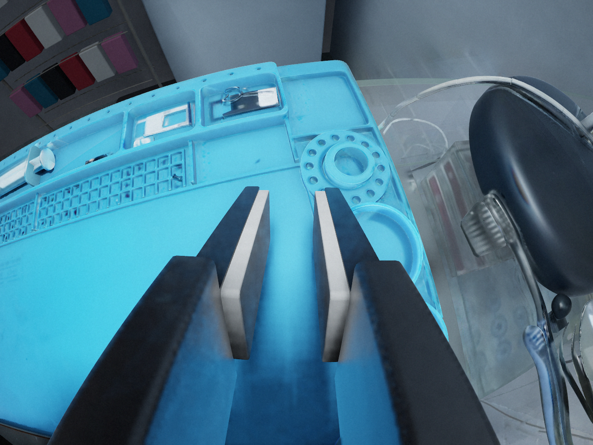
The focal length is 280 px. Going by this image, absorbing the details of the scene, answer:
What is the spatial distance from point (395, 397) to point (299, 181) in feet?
0.352

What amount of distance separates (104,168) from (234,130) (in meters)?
0.073

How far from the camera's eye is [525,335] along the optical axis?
9.3 cm

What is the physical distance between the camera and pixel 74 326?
3.90 inches

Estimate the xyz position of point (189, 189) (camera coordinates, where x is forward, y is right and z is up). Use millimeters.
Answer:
(120, -48, 15)

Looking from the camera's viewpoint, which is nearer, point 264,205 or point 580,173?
point 264,205

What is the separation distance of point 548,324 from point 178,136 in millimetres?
201

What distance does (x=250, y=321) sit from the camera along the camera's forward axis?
5.1 centimetres

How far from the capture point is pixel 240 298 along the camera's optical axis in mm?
42

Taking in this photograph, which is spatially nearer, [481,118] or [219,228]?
[219,228]

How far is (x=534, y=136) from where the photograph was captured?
0.351 feet

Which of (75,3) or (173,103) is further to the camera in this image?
(75,3)

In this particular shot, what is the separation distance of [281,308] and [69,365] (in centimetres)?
11.1

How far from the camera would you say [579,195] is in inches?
3.78

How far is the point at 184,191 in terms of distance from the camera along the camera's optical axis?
11.9cm

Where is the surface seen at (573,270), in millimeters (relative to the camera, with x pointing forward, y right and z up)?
(88, 134, -23)

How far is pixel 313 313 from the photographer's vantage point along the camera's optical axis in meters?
0.104
